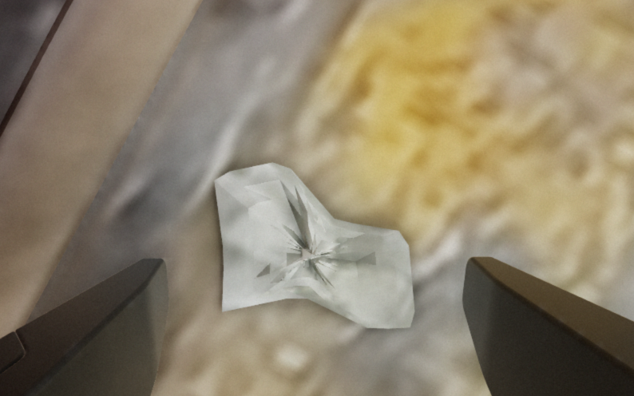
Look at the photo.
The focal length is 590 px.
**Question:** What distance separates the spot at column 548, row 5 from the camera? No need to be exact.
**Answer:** 12 centimeters

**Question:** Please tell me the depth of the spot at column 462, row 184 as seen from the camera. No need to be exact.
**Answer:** 12 centimeters

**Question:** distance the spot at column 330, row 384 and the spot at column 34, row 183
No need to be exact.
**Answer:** 7 centimeters

